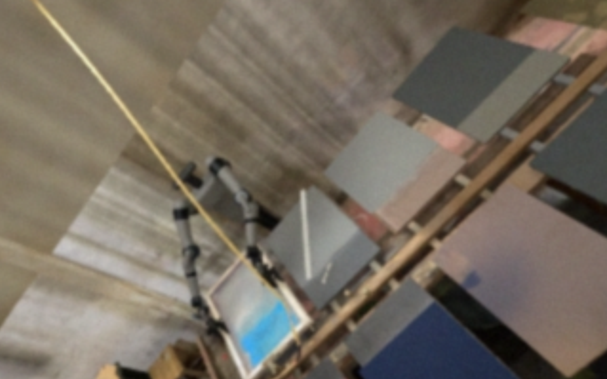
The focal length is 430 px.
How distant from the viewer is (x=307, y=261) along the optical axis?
88.38 inches

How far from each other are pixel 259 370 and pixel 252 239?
660 millimetres

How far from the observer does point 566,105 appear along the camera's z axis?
188.1cm

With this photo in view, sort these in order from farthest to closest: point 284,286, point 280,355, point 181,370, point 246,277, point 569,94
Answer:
point 181,370, point 246,277, point 284,286, point 280,355, point 569,94

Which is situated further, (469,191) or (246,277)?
(246,277)

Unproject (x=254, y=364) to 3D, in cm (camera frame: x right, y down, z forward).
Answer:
(-24.3, 89.7, 212.2)

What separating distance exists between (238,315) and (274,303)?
262 mm

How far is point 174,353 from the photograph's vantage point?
10.184ft

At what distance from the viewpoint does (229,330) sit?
233.4 centimetres

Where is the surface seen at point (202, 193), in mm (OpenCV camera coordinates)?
(-549, 14, 2324)

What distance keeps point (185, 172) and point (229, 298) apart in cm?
78.7

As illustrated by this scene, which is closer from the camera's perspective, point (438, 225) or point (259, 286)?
point (438, 225)

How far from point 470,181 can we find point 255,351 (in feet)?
4.142

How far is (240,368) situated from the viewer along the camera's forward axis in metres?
2.129

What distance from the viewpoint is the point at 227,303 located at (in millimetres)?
2443

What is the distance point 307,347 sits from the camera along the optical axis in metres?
1.989

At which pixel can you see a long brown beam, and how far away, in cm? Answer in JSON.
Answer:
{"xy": [585, 80], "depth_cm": 188.3}

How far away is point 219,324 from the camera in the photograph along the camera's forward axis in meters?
2.273
